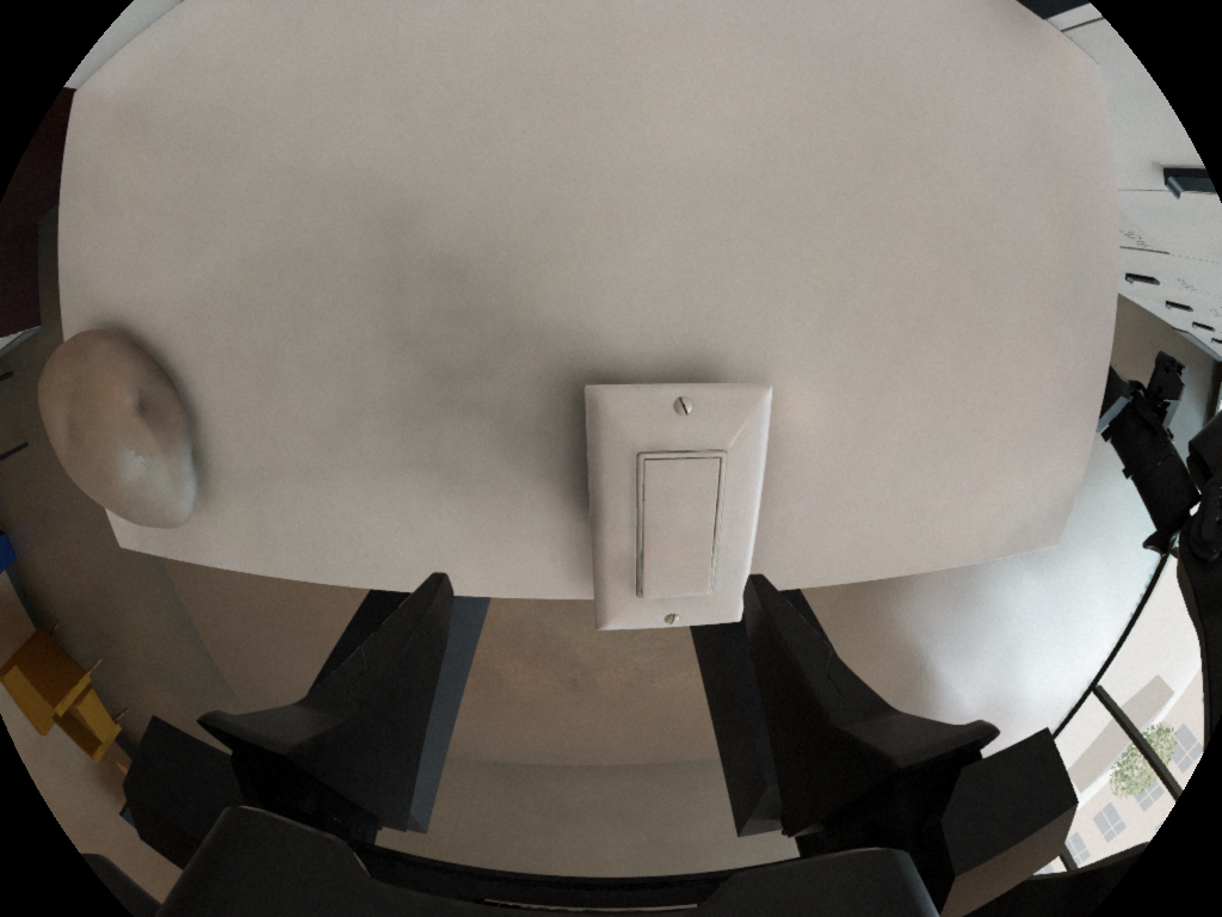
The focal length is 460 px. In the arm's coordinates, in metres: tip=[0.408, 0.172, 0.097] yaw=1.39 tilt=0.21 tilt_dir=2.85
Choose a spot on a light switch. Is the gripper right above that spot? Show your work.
Light switch: pixel (684, 466)
Spot straight below the gripper: (597, 501)
Error right in the picture: about 0.033 m
Error up in the picture: about 0.016 m
Picture right, in the arm's axes = (cos(yaw), sin(yaw)) = (cos(1.39), sin(1.39)) = (0.180, 0.984)
Picture up, in the arm's axes = (-sin(yaw), cos(yaw)) = (-0.984, 0.180)
Move = error right * picture right + error up * picture up = 0.033 * (0.180, 0.984) + 0.016 * (-0.984, 0.180) = (-0.010, 0.035) m
Goal = tip + move = (0.408, 0.172) + (-0.010, 0.035) = (0.398, 0.207) m
Distance to move = sqrt((-0.010)^2 + 0.035^2) = 0.036 m
Lined up (within 0.02 m)? 0.036 >= 0.02, so no
